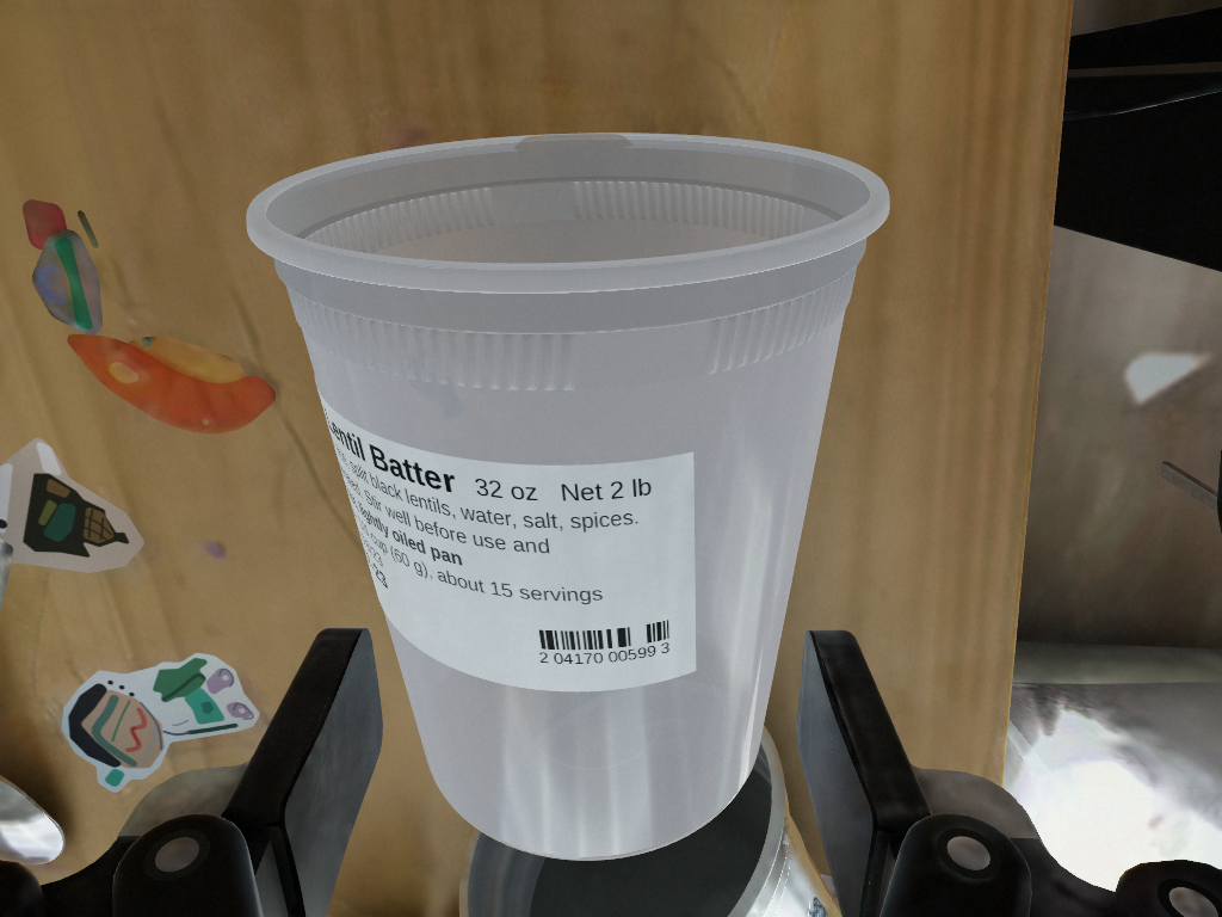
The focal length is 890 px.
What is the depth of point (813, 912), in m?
0.240
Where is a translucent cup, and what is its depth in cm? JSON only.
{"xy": [630, 442], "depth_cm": 13.7}
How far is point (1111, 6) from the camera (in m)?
1.060
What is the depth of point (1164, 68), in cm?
68.7
